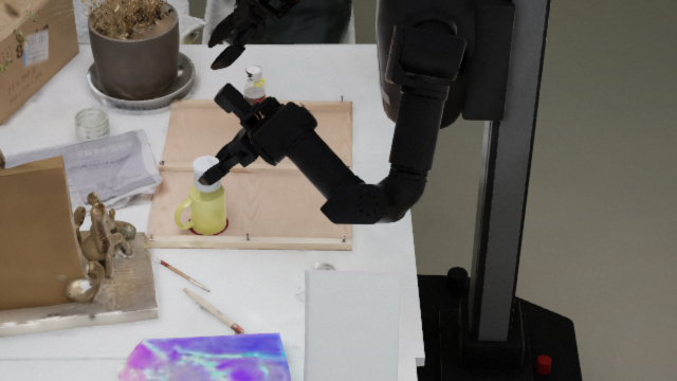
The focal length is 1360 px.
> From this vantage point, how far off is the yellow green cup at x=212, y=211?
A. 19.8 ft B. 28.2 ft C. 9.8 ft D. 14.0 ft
C. 9.8 ft
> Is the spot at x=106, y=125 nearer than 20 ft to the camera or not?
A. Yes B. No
A. Yes
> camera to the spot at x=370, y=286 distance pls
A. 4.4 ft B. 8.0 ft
B. 8.0 ft
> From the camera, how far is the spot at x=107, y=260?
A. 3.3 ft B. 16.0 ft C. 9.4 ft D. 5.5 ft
C. 9.4 ft
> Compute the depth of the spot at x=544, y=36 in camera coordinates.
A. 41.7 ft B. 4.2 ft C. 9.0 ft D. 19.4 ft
C. 9.0 ft
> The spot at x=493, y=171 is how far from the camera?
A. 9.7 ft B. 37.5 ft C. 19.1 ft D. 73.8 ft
A. 9.7 ft
